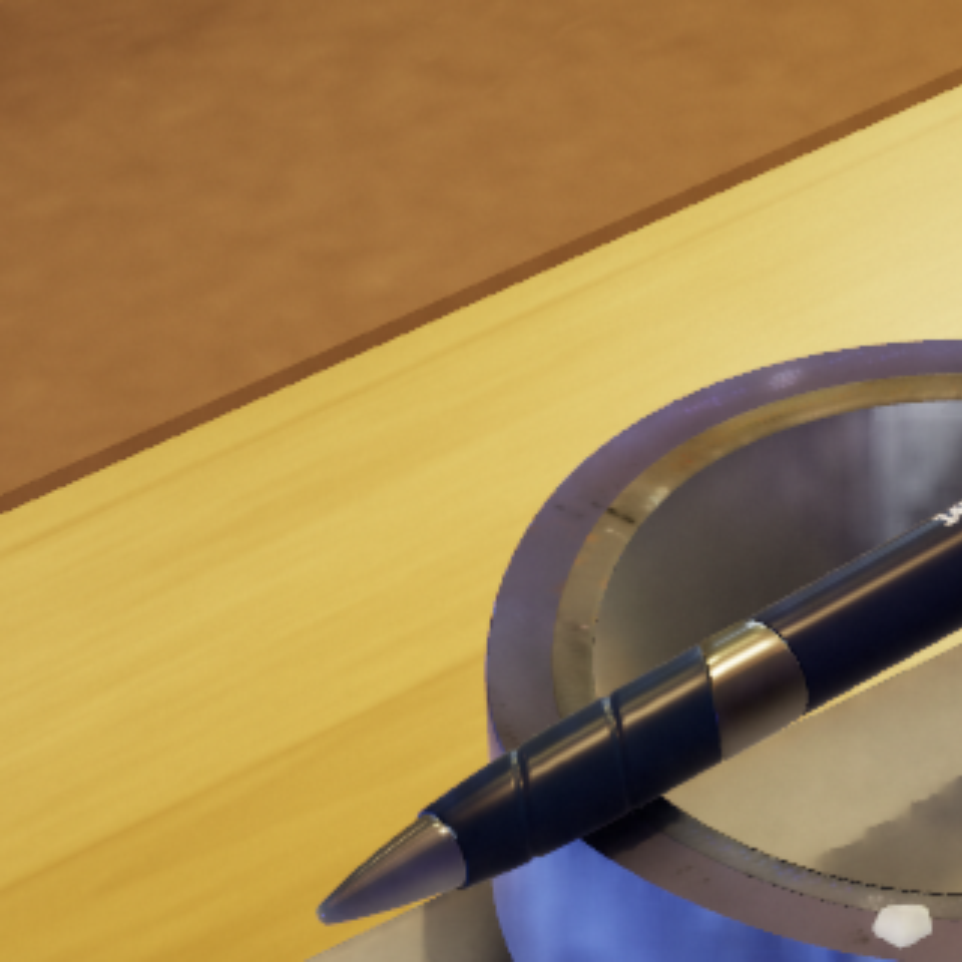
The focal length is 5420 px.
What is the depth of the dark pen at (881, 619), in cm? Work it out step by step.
Real size ~ 1.1 cm
Opposite edges: (850, 562), (904, 661)
Size in pixels = sqrt((904 - 850)**2 + (661 - 562)**2) = 113 px
Depth = focal length * real size / size in pixels = 5420 * 1.1 / 113 = 52.8 cm
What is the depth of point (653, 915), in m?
0.511
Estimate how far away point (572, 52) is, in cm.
196.5
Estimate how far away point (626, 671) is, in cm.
55.0
